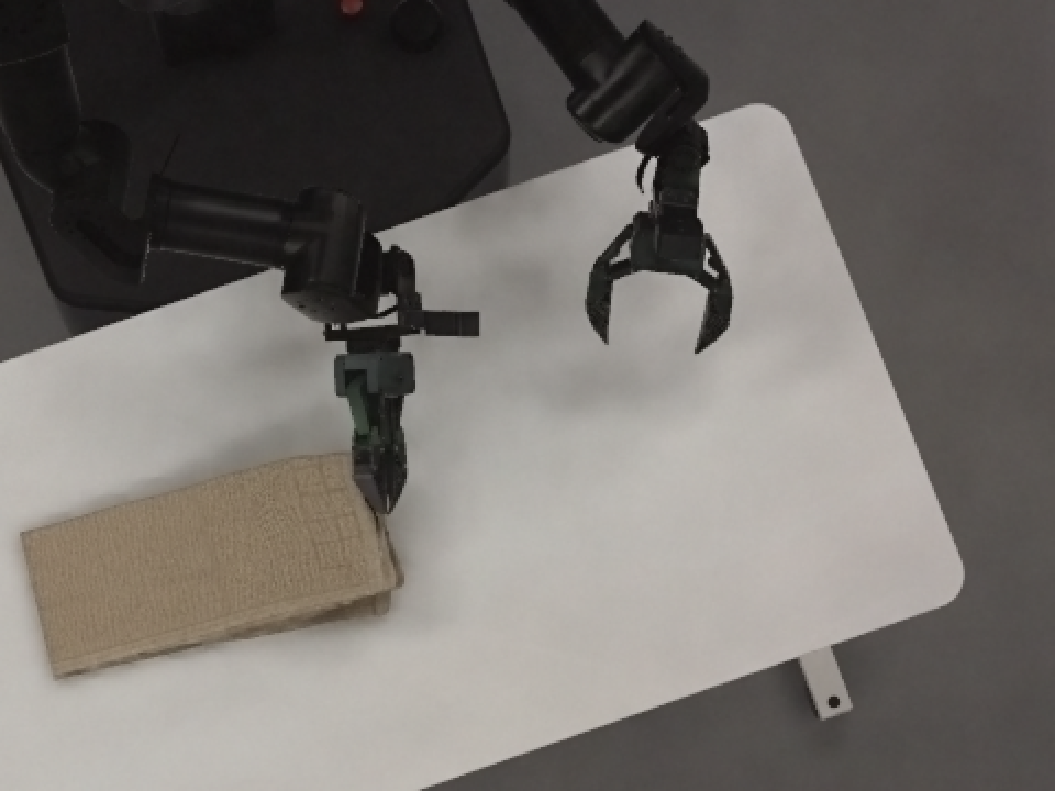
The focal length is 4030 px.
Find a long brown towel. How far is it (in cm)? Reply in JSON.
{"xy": [253, 546], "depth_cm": 438.0}
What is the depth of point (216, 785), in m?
4.373
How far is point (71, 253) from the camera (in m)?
4.986
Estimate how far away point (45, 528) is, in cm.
442.1
